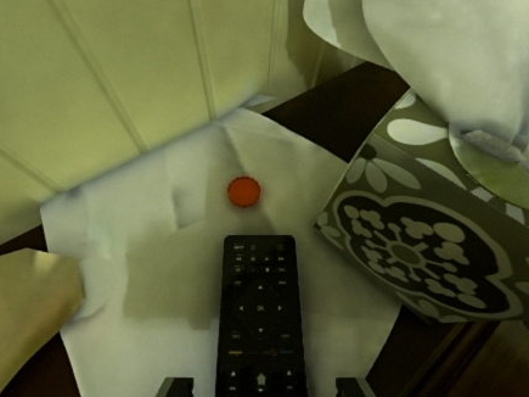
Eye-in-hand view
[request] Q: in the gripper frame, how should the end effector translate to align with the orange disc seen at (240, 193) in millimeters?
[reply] Jog 21mm to the left and 109mm up.
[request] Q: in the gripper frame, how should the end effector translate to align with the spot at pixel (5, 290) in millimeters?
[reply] Jog 194mm to the left and 35mm up.
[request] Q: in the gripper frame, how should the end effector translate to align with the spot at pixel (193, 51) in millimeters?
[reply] Jog 59mm to the left and 230mm up.
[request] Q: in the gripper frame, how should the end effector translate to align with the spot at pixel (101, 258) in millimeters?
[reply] Jog 134mm to the left and 54mm up.
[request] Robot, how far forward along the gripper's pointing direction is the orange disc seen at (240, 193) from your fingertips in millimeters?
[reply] Roughly 93mm.
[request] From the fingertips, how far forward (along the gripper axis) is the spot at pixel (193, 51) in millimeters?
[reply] 59mm along the approach axis.
